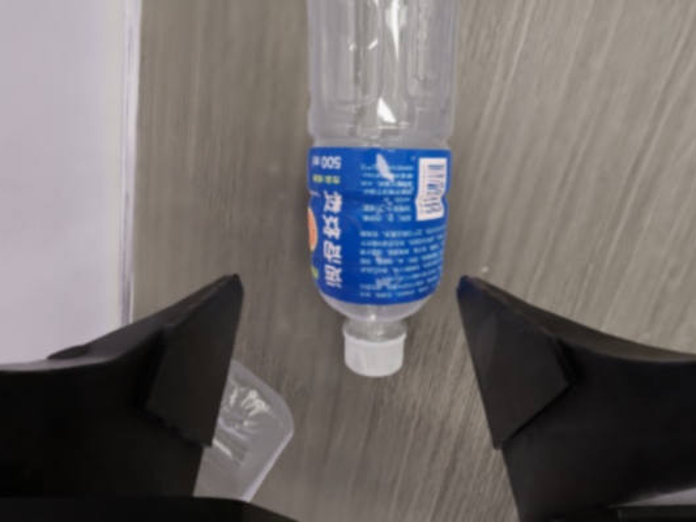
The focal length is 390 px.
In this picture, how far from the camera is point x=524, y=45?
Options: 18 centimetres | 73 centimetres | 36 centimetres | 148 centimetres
18 centimetres
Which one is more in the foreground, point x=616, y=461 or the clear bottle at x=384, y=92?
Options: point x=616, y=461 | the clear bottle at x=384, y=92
point x=616, y=461
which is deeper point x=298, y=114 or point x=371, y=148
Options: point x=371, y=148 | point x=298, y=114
point x=298, y=114
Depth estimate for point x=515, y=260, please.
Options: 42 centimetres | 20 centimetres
20 centimetres
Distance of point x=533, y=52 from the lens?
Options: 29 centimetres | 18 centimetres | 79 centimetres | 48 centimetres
18 centimetres
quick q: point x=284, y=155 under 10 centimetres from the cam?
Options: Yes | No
No
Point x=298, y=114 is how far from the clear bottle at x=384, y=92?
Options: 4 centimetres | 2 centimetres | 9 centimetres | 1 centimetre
9 centimetres
